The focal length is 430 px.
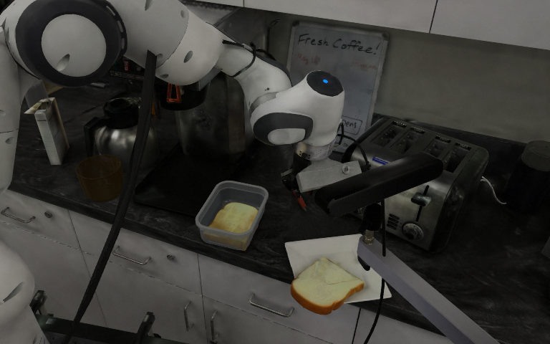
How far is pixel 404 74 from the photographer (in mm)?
1210

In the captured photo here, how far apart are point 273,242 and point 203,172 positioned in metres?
0.32

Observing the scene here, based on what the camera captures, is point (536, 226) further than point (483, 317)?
Yes

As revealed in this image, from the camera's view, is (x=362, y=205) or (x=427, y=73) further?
(x=427, y=73)

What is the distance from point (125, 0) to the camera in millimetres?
544

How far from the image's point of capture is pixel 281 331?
1066 mm

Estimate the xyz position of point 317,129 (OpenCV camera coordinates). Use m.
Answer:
(0.080, -0.080, 0.803)

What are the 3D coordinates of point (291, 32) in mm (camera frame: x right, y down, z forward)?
(48, -415, 1271)

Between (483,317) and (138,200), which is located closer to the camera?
(483,317)

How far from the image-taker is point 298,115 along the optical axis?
0.77 meters

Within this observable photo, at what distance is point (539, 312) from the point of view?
0.85 meters

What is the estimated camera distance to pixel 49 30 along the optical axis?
17.87 inches

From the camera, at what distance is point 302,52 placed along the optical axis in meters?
1.26

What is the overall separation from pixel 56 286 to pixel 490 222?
4.412 ft

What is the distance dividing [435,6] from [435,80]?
40.2cm

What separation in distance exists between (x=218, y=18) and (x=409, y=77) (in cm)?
59.4

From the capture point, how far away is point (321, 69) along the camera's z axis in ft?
4.13
